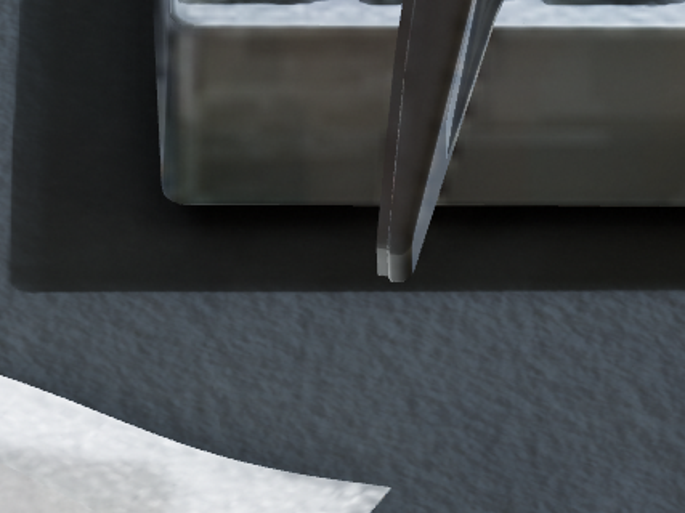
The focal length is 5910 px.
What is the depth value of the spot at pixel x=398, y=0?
0.621 m
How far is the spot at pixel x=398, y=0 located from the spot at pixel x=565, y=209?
0.034 m
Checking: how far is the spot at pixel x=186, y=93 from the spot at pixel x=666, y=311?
0.056 m
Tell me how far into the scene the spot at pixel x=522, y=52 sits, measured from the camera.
0.620 m
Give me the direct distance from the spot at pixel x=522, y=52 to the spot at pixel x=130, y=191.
0.047 m
